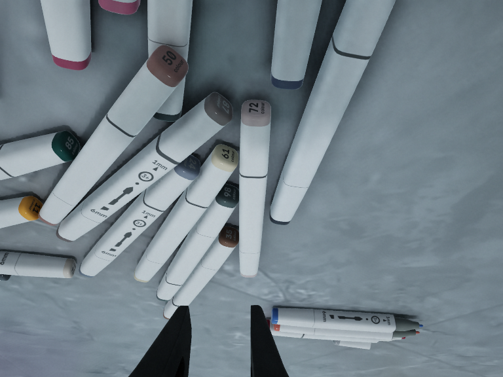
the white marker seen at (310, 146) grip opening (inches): 0.7
